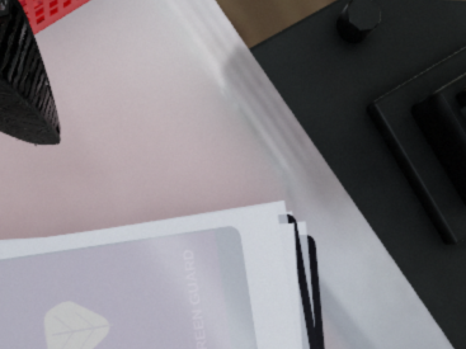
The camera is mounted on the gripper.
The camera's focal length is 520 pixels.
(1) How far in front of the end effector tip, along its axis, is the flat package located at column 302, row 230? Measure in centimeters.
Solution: 7.6
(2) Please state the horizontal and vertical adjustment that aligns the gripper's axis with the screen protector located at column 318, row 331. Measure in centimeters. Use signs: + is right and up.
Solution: [9.7, -2.8]
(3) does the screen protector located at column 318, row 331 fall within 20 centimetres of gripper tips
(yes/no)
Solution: yes
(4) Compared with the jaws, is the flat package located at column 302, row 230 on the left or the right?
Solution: right
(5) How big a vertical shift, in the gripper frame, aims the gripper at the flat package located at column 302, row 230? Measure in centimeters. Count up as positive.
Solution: 2.4
